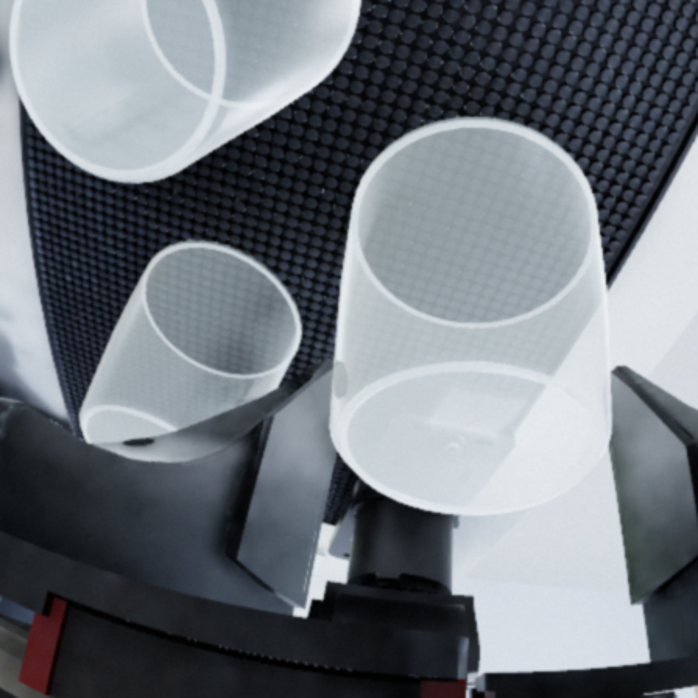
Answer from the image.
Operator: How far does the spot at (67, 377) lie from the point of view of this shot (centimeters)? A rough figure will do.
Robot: 36
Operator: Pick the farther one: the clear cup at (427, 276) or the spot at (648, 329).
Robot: spot at (648, 329)
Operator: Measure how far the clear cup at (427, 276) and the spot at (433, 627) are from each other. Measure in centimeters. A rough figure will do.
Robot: 20
